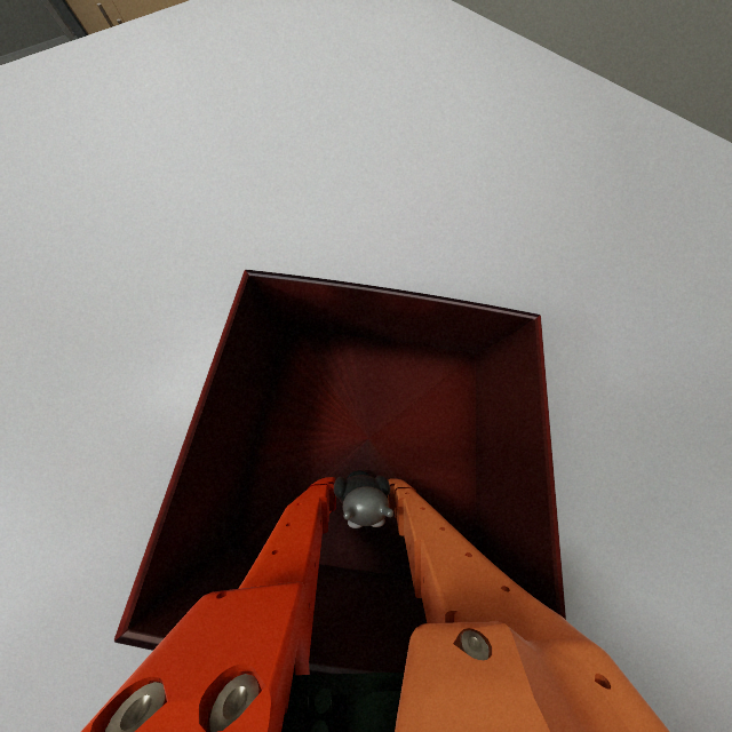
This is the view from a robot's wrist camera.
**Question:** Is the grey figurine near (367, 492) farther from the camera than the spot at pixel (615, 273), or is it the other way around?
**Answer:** the spot at pixel (615, 273)

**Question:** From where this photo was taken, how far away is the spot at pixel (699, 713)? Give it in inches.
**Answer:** 3.8 inches

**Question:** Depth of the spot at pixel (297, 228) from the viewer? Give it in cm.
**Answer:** 16.4 centimeters

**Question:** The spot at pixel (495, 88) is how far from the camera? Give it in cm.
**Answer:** 22.2 centimeters

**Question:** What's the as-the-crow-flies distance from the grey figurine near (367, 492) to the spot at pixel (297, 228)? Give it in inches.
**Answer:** 6.8 inches

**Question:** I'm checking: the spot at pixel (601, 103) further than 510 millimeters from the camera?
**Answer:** no

